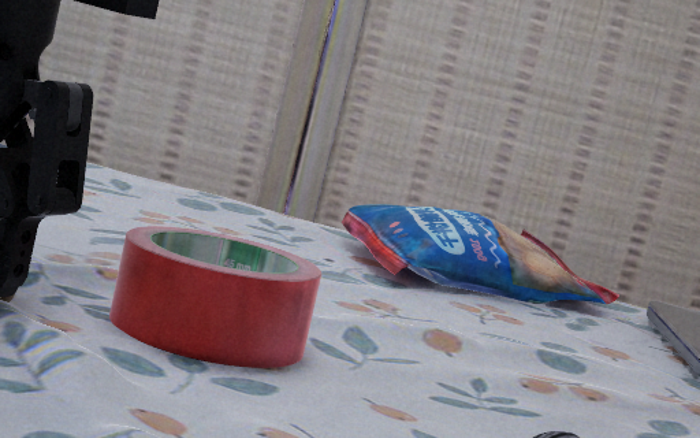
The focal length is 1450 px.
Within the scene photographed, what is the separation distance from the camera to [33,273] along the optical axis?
0.767 m

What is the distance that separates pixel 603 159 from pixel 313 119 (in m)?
0.255

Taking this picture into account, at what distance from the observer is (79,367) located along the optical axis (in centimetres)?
59.7

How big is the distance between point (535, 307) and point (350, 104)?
31.2 cm

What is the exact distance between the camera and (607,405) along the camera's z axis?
0.782 meters

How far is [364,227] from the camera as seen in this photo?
1.053 meters

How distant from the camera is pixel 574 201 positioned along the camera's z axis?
4.162 feet

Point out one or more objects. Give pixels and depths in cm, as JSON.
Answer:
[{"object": "red tape roll", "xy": [216, 301], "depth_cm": 68.3}]

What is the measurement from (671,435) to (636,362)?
0.564 ft

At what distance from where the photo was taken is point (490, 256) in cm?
102.5

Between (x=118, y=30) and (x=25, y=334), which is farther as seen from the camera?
(x=118, y=30)

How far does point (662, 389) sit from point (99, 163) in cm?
59.3

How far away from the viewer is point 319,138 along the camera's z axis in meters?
1.260

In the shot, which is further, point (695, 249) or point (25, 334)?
point (695, 249)

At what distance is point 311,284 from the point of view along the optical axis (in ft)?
2.337

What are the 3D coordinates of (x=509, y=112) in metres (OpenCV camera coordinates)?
(0.138, -0.092, 1.257)

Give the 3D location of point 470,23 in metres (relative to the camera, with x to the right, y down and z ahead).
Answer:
(0.104, -0.167, 1.245)

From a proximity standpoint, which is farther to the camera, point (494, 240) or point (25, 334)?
point (494, 240)
